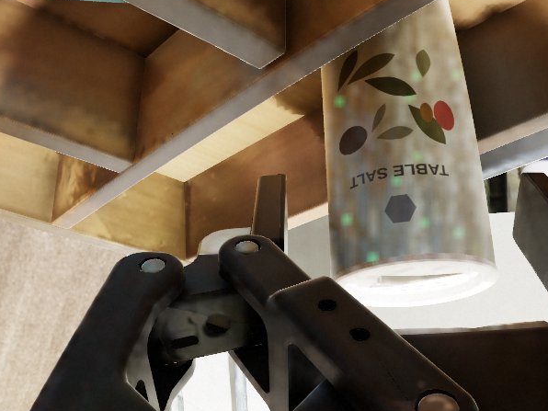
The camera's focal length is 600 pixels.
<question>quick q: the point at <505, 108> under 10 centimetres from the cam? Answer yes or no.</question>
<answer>no</answer>
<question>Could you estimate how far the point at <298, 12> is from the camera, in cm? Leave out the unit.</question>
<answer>14.0</answer>
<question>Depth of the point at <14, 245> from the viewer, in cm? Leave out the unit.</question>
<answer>78.8</answer>
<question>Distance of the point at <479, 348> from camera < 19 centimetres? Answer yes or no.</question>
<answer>yes</answer>
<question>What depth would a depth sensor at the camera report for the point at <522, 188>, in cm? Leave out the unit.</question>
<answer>15.7</answer>
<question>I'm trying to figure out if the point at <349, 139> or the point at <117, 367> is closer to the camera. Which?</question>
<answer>point at <117, 367></answer>
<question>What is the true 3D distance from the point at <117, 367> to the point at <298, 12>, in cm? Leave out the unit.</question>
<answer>9.3</answer>
